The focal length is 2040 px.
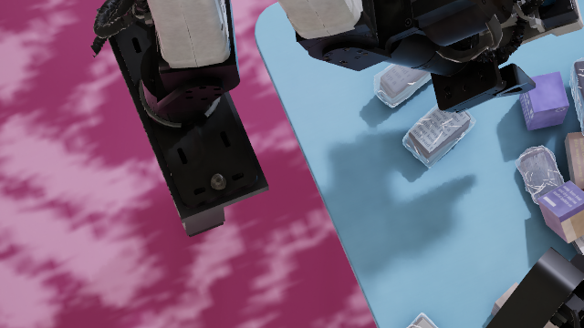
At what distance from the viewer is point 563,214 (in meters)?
1.820

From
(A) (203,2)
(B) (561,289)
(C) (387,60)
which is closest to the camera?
(B) (561,289)

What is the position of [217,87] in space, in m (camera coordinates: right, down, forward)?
(-0.060, -0.062, 1.653)

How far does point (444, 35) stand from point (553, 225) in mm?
286

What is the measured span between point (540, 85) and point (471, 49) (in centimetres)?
19.6

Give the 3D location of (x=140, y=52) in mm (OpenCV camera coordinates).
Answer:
(-133, -98, 1786)

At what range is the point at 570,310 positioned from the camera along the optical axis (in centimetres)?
129.0

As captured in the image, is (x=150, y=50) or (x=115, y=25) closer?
(x=115, y=25)

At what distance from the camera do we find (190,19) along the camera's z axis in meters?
1.559

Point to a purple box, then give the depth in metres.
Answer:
(570, 215), 1.823 metres

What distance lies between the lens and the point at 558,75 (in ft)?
6.103

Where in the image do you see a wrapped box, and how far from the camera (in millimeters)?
(435, 141), 1858 millimeters

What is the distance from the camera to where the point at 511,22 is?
170.9 centimetres

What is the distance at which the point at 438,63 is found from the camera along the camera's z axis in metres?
1.703

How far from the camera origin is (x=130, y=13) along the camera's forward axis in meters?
1.585

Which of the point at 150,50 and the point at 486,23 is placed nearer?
the point at 486,23

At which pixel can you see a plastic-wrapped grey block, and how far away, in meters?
(541,161), 1.864 meters

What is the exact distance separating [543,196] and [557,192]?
13 millimetres

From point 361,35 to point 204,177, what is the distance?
22.6 cm

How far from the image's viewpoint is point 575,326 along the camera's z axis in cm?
128.7
